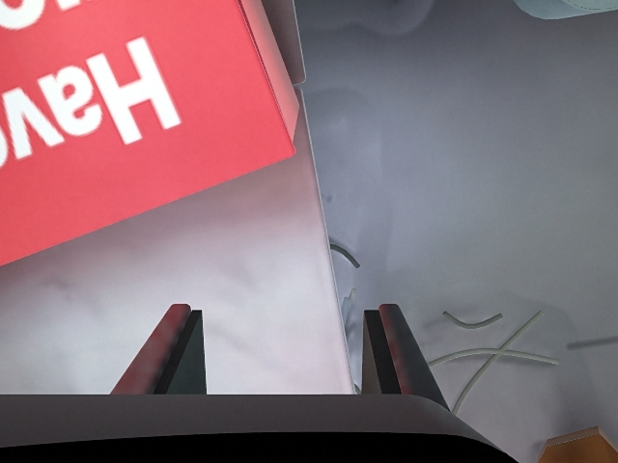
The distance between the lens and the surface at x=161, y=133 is 18.3 cm.
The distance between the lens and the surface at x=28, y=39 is 17.5 cm.
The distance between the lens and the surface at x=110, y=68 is 17.7 cm.
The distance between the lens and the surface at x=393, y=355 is 9.9 cm.
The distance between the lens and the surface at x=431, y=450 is 2.5 cm.
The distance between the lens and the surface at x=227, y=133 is 18.2 cm.
